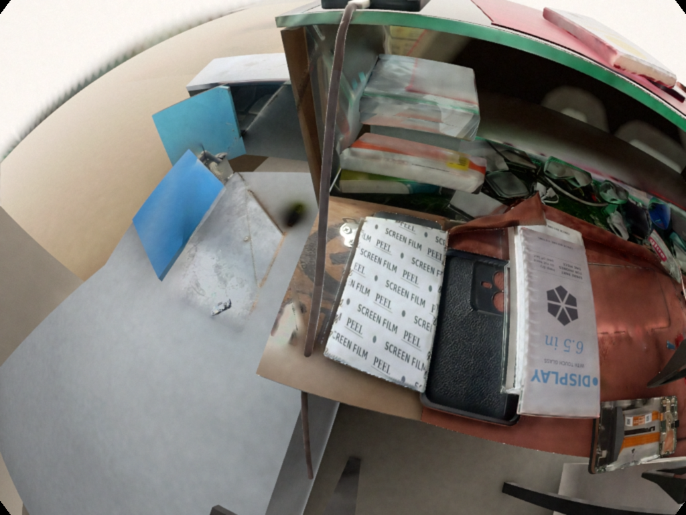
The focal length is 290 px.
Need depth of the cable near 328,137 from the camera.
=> 6 inches, roughly.
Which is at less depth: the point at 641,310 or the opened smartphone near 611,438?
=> The opened smartphone near 611,438 is in front.
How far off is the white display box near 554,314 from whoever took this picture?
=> It's roughly 8 inches from the lens.
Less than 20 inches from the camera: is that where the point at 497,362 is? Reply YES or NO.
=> YES
